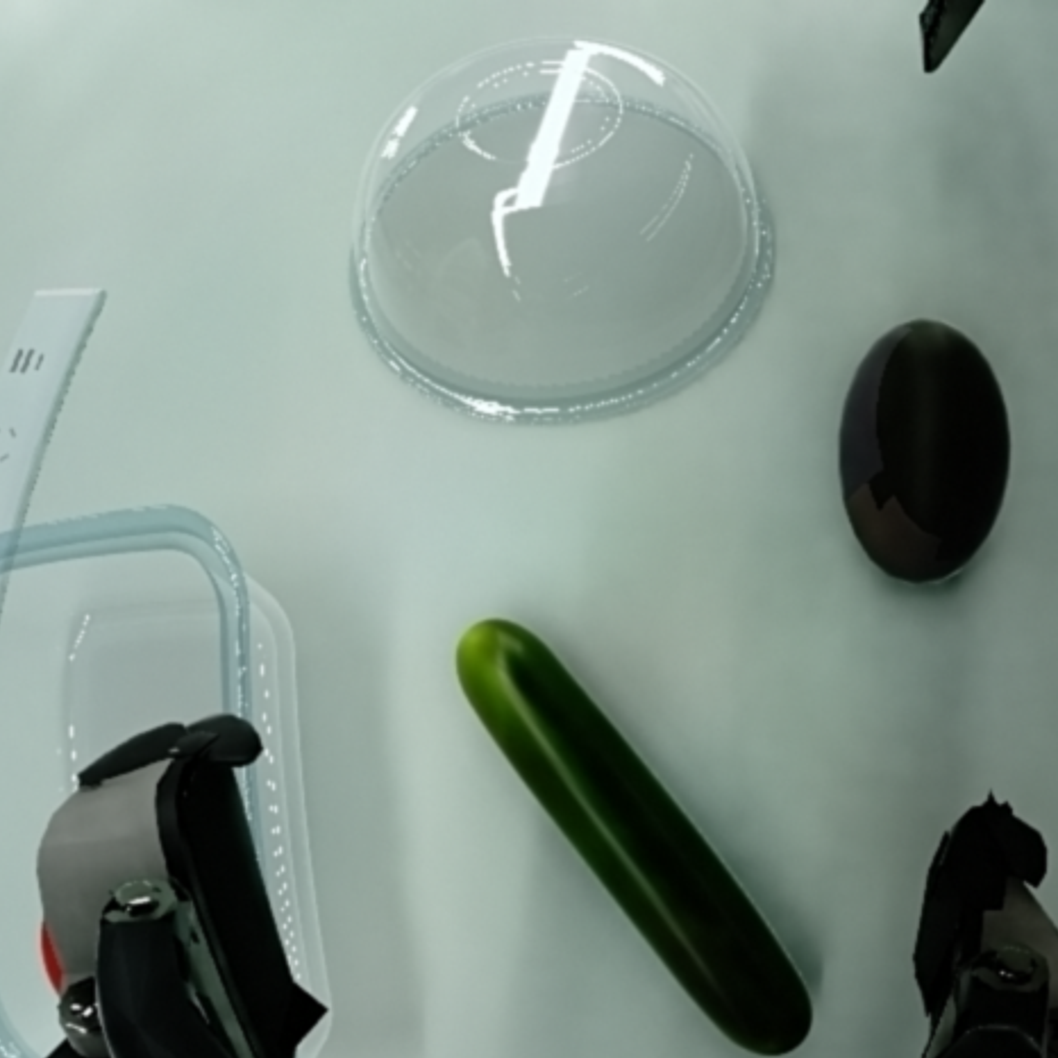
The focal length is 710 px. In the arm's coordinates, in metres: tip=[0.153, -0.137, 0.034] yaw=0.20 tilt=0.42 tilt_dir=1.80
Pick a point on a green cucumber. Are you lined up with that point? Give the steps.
Green cucumber: pixel (750, 1000)
Going straight down, the gripper lands at: (613, 790)
Error right in the image ≈ 0.038 m
Error up in the image ≈ -0.063 m
Image right, in the arm's axes = (cos(yaw), sin(yaw)) = (cos(0.20), sin(0.20)) = (0.980, 0.199)
Image up, in the arm's axes = (-sin(yaw), cos(yaw)) = (-0.199, 0.980)
Move = error right × image right + error up × image up = 0.038 × (0.980, 0.199) + (-0.063) × (-0.199, 0.980) = (0.050, -0.054) m
Target = tip + move = (0.153, -0.137) + (0.050, -0.054) = (0.203, -0.191) m
Length of the move = √(0.050² + (-0.054)²) = 0.074 m
Lined up (within 0.02 m)? 0.074 ≥ 0.02, so no
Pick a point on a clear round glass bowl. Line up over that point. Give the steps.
Clear round glass bowl: pixel (611, 282)
Going straight down, the gripper lands at: (613, 790)
Error right in the image ≈ -0.002 m
Error up in the image ≈ 0.143 m
Image right, in the arm's axes = (cos(yaw), sin(yaw)) = (cos(0.20), sin(0.20)) = (0.980, 0.199)
Image up, in the arm's axes = (-sin(yaw), cos(yaw)) = (-0.199, 0.980)
Move = error right × image right + error up × image up = -0.002 × (0.980, 0.199) + 0.143 × (-0.199, 0.980) = (-0.030, 0.140) m
Target = tip + move = (0.153, -0.137) + (-0.030, 0.140) = (0.123, 0.003) m
Length of the move = √((-0.030)² + 0.140²) = 0.143 m
Already lined up (within 0.02 m)? 0.143 ≥ 0.02, so no
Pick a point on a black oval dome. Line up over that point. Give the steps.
Black oval dome: pixel (927, 452)
Going straight down, the gripper lands at: (613, 790)
Error right in the image ≈ 0.094 m
Error up in the image ≈ 0.096 m
Image right, in the arm's axes = (cos(yaw), sin(yaw)) = (cos(0.20), sin(0.20)) = (0.980, 0.199)
Image up, in the arm's axes = (-sin(yaw), cos(yaw)) = (-0.199, 0.980)
Move = error right × image right + error up × image up = 0.094 × (0.980, 0.199) + 0.096 × (-0.199, 0.980) = (0.073, 0.113) m
Target = tip + move = (0.153, -0.137) + (0.073, 0.113) = (0.226, -0.024) m
Length of the move = √(0.073² + 0.113²) = 0.135 m
Already lined up (within 0.02 m)? 0.135 ≥ 0.02, so no
